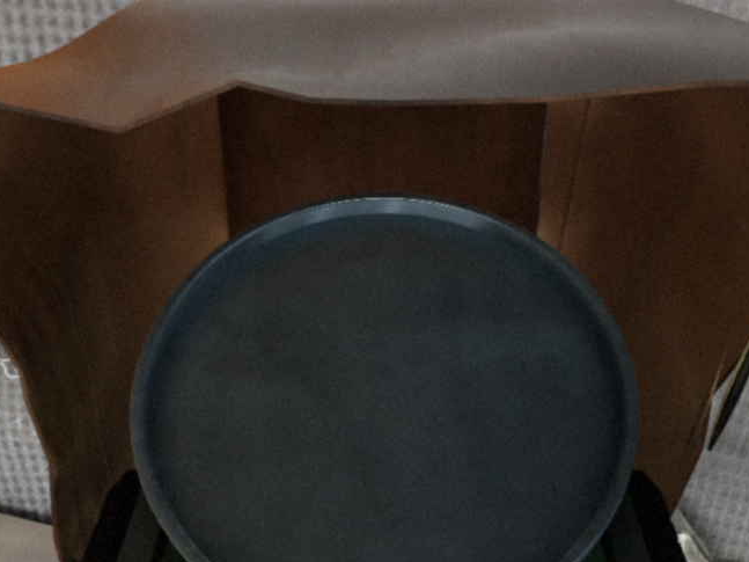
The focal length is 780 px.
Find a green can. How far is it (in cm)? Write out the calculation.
Location: (372, 379)
Edge pixels: (131, 429), (638, 429)
Apparent size = 638 - 131 = 507 px
True size ≈ 6.6 cm
Depth = focal length * true size / apparent size = 780 * 6.6 / 507 = 10.2 cm
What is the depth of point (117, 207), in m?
0.20
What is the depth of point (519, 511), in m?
0.10
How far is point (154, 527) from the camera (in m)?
0.12
